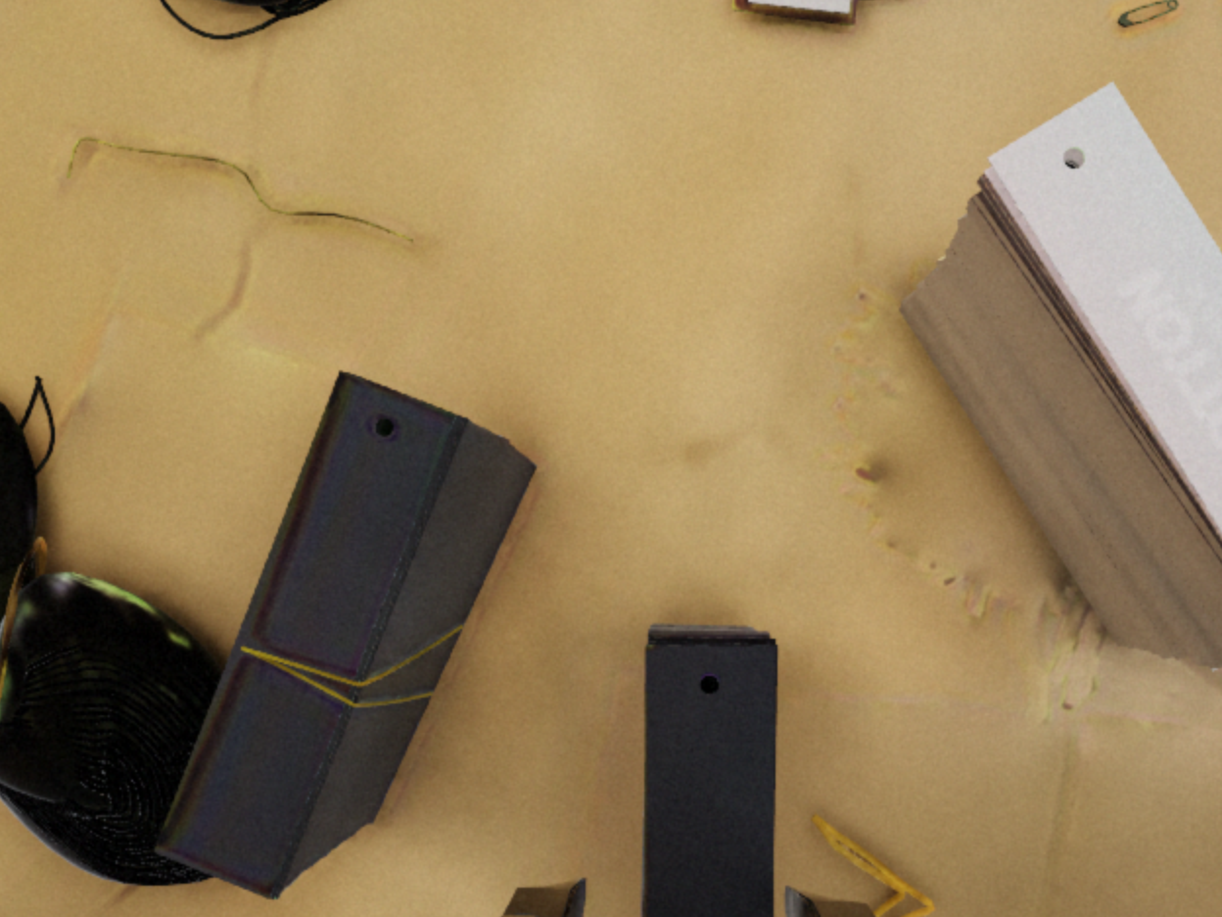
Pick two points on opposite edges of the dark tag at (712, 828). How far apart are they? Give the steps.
Actual span ≈ 3.1 cm
Edges: (644, 828), (773, 829)
Span in the image = √((773 − 644)² + (829 − 828)²) = 129 px
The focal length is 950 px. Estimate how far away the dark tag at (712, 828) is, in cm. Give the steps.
Distance = focal length × actual span ÷ span in the image = 950 × 3.1 ÷ 129 = 22.8 cm
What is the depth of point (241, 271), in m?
0.314
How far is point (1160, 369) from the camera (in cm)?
19.4
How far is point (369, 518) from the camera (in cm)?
23.4
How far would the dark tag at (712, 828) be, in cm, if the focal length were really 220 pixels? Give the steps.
Distance = focal length × actual span ÷ span in the image = 220 × 3.1 ÷ 129 = 5.3 cm
